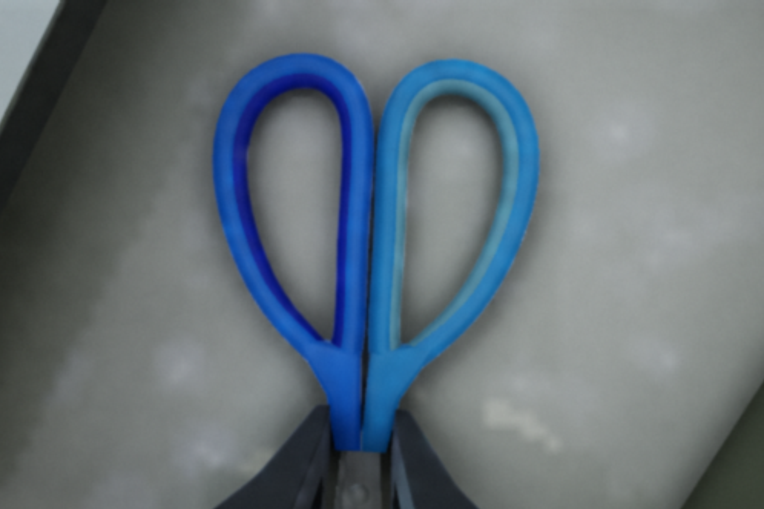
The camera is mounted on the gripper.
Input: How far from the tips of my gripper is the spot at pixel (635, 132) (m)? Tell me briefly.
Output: About 0.087 metres from the spot at pixel (635, 132).
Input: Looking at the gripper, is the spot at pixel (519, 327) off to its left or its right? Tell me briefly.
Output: Should be right.
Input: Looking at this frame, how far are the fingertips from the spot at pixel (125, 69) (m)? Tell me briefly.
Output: I'd put it at 0.094 metres.
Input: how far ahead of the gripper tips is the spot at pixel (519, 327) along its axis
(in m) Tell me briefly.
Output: The spot at pixel (519, 327) is 0.011 metres ahead.
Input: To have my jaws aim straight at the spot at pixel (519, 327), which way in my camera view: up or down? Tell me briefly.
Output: Move the hand up.
